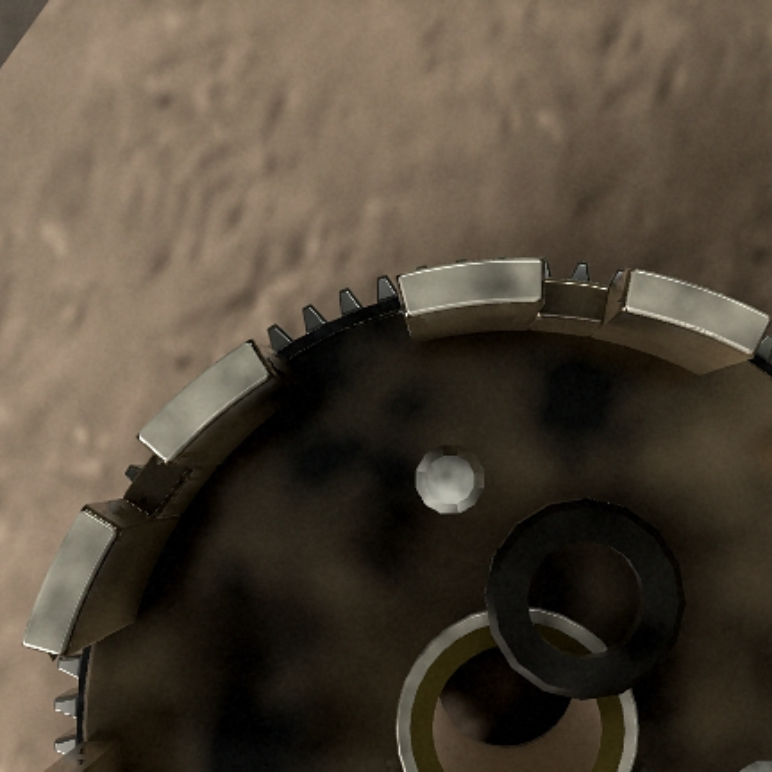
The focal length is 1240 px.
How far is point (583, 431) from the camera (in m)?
0.152
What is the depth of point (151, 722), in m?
0.151
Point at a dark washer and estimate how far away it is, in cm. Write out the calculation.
Position in the image: (511, 592)
Edges: (487, 576), (682, 621)
Size in the image = sqrt((682 - 487)**2 + (621 - 576)**2) = 200 px
True size ~ 2.4 cm
Depth = focal length * true size / size in the image = 1240 * 2.4 / 200 = 14.9 cm
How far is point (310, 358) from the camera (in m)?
0.153
